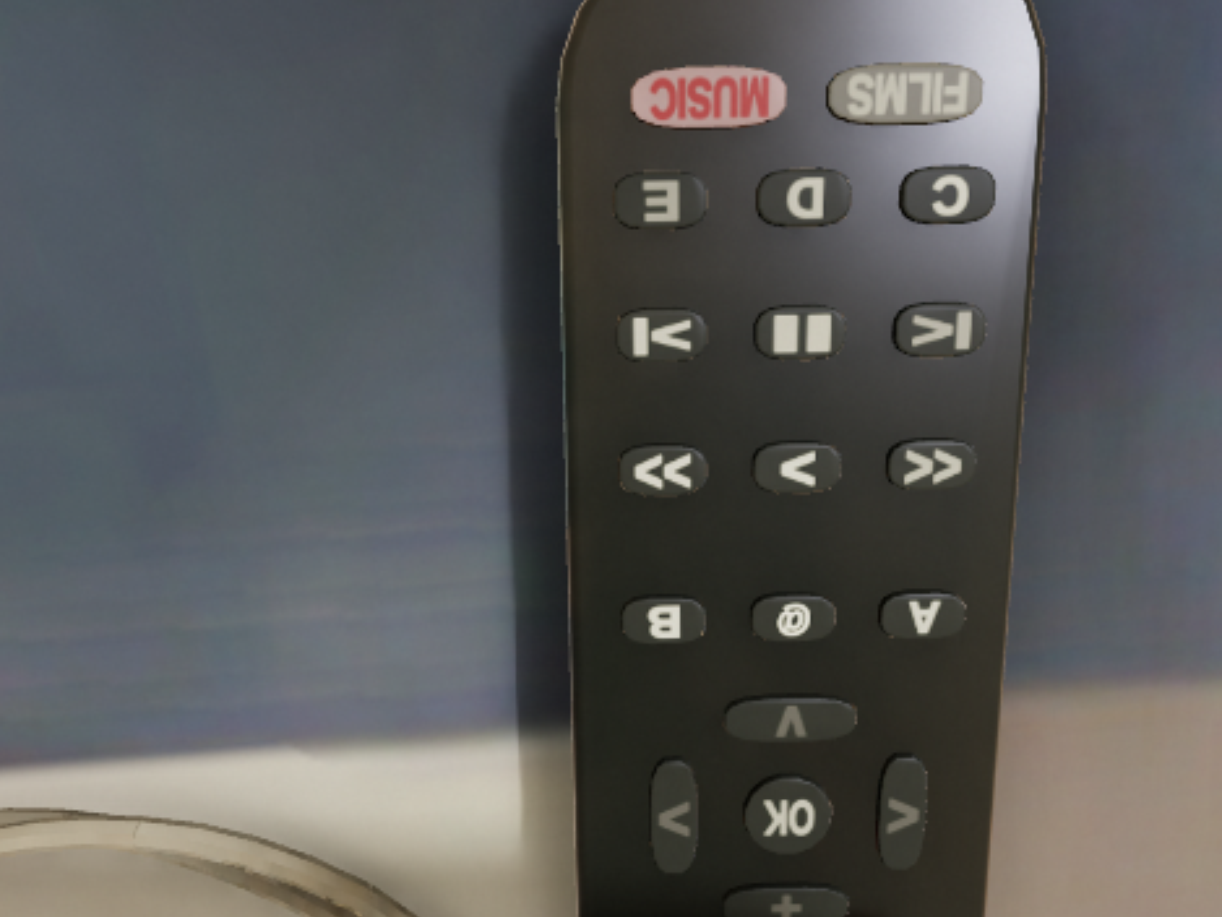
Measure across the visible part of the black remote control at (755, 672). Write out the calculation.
Actual size: about 5.1 cm
Edge pixels: (570, 672), (1002, 672)
Size in the image = 1002 - 570 = 432 px
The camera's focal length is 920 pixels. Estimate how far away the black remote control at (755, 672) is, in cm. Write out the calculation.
Depth = focal length * actual size / size in the image = 920 * 5.1 / 432 = 10.9 cm
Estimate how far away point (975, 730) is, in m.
0.11
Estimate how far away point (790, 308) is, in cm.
9.8
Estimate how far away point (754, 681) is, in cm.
10.9
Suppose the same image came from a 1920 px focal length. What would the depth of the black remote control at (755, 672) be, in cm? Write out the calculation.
Depth = focal length * actual size / size in the image = 1920 * 5.1 / 432 = 22.7 cm
